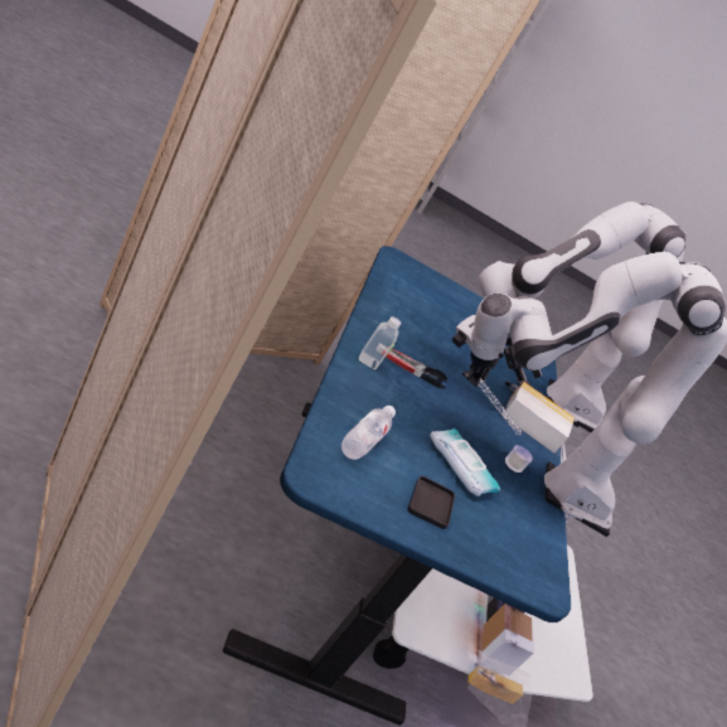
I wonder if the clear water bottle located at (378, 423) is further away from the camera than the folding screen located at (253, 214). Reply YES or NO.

YES

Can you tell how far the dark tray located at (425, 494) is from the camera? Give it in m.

1.8 meters

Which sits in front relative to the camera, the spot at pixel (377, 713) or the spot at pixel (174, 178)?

the spot at pixel (174, 178)

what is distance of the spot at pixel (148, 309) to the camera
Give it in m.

1.6 meters

